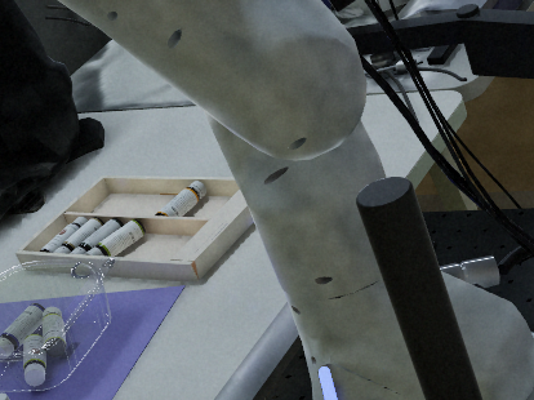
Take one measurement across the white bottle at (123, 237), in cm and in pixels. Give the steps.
Physical size: about 6.2 cm
Edges: (102, 252), (142, 224)
Size in the image = sqrt((142 - 102)^2 + (252 - 224)^2) = 49 px
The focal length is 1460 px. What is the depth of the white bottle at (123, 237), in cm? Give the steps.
Distance = focal length * physical size / size in the image = 1460 * 6.2 / 49 = 184.7 cm
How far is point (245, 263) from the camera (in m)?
1.677
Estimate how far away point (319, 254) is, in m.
1.118
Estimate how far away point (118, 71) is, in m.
2.296
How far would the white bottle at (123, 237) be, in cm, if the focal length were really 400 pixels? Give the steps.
Distance = focal length * physical size / size in the image = 400 * 6.2 / 49 = 50.6 cm
